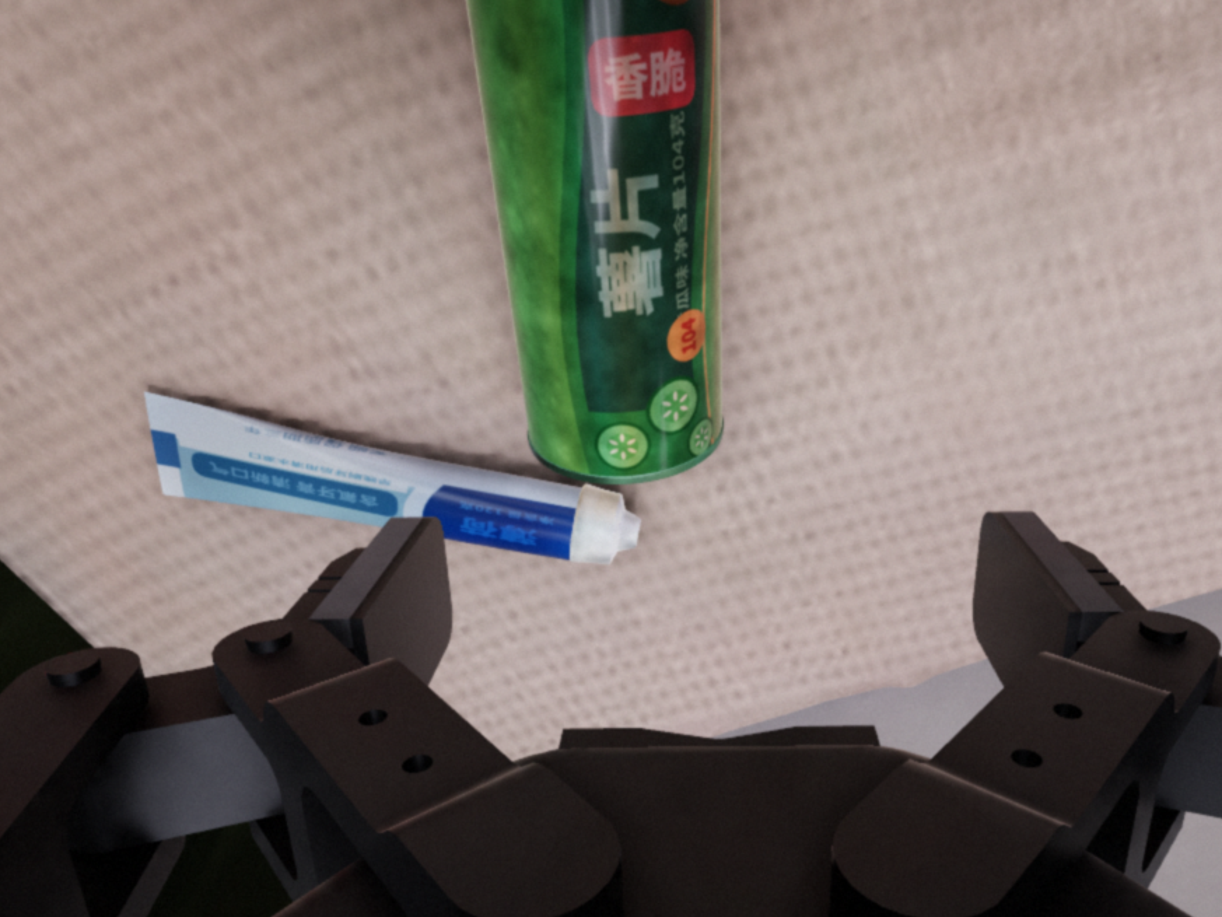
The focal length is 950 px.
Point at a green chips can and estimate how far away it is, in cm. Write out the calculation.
Pixel: (648, 189)
Opposite edges: (500, 231), (720, 229)
Span in the image = √((720 - 500)² + (231 - 229)²) = 220 px
True span ≈ 6.4 cm
Distance from the camera = focal length · true span / span in the image = 950 · 6.4 / 220 = 27.6 cm
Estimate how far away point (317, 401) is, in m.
0.366
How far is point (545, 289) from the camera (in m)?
0.273
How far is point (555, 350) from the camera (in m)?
0.284
